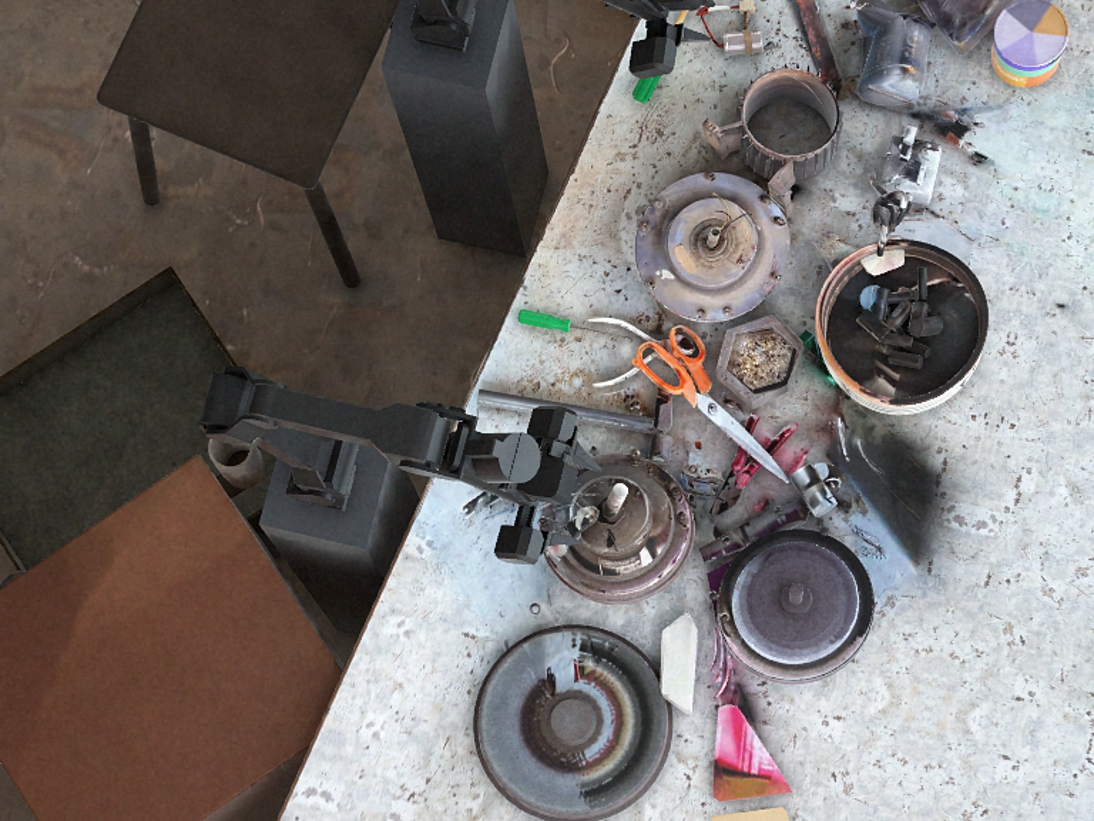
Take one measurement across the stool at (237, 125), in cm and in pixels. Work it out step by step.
Real span ≈ 33.7 cm
Opposite edges: (102, 106), (337, 139)
Apparent span = √((337 − 102)² + (139 − 106)²) = 237 px
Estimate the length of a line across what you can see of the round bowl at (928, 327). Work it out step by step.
Real span ≈ 20.8 cm
Opposite edges: (830, 273), (986, 336)
Apparent span = √((986 − 830)² + (336 − 273)²) = 168 px
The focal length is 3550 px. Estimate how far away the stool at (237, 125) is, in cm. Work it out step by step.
Distance from the camera = focal length × real span ÷ apparent span = 3550 × 33.7 ÷ 237 = 504.8 cm
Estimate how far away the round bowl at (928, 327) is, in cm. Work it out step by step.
Distance from the camera = focal length × real span ÷ apparent span = 3550 × 20.8 ÷ 168 = 439.5 cm
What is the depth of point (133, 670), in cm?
448.6
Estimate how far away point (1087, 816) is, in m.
4.341
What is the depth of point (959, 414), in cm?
446.0
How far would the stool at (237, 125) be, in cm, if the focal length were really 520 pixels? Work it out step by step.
Distance from the camera = focal length × real span ÷ apparent span = 520 × 33.7 ÷ 237 = 73.9 cm
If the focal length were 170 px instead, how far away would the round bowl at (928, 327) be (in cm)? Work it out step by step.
Distance from the camera = focal length × real span ÷ apparent span = 170 × 20.8 ÷ 168 = 21.0 cm
